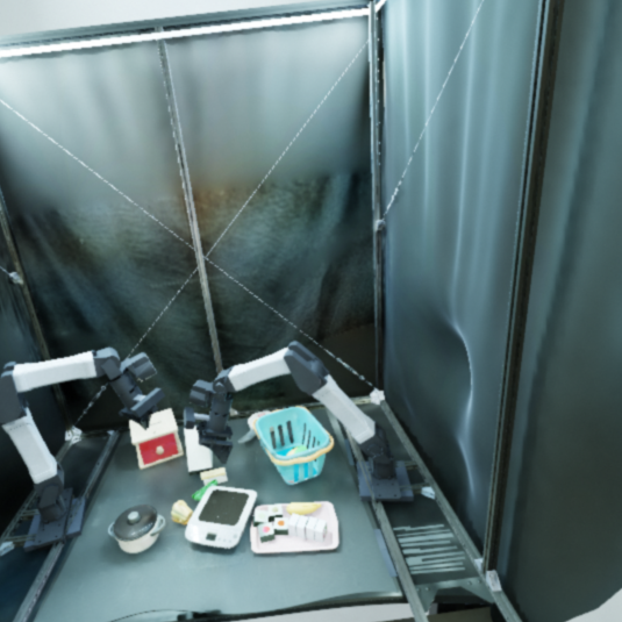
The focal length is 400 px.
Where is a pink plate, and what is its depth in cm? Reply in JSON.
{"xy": [302, 544], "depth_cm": 98.7}
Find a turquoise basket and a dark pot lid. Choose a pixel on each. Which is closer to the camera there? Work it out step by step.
Turquoise basket: pixel (301, 465), depth ≈ 114.0 cm
Dark pot lid: pixel (123, 528), depth ≈ 101.2 cm
Comparison: 101.2 < 114.0
Closer: dark pot lid
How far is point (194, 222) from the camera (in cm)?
126.9
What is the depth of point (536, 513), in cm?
72.7
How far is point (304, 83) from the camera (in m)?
1.181
